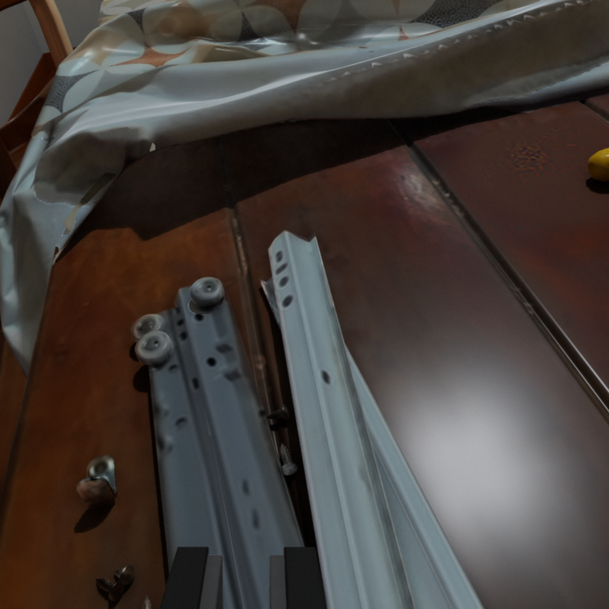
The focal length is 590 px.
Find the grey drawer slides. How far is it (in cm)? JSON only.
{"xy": [264, 529], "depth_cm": 21.1}
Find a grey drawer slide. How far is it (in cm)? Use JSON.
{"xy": [187, 432], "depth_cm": 24.8}
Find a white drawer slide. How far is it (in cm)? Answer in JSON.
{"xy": [378, 578], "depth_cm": 18.5}
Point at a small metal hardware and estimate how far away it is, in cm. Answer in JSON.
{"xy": [102, 484], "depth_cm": 23.1}
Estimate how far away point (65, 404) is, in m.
0.283
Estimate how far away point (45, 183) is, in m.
0.422
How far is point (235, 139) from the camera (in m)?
0.462
